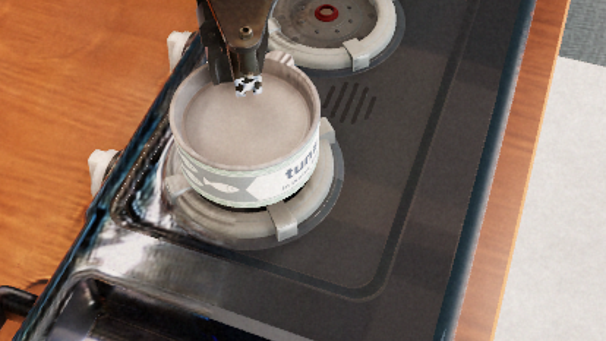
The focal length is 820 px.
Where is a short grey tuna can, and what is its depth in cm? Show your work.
Position in the image: (264, 142)
Opposite edges: (175, 146), (320, 118)
Apparent span = √((320 − 175)² + (146 − 118)²) = 148 px
Real span ≈ 6.3 cm
Distance = focal length × real span / apparent span = 820 × 6.3 / 148 = 34.9 cm
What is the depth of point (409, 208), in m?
0.379
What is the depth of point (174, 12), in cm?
53.4
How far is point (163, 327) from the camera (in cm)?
36.6
